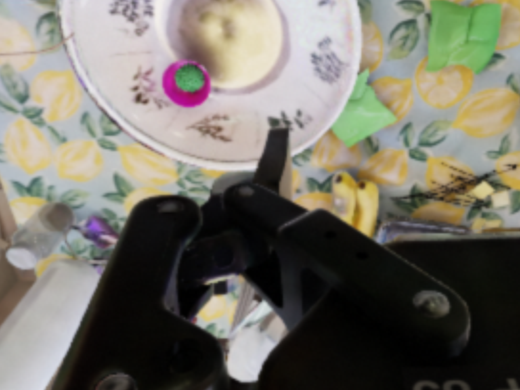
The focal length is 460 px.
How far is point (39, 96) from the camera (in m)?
0.640
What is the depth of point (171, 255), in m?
0.095
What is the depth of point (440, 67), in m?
0.586
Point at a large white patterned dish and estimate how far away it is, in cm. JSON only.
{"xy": [278, 29], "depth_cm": 57.0}
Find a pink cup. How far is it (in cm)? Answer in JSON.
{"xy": [167, 75], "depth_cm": 57.4}
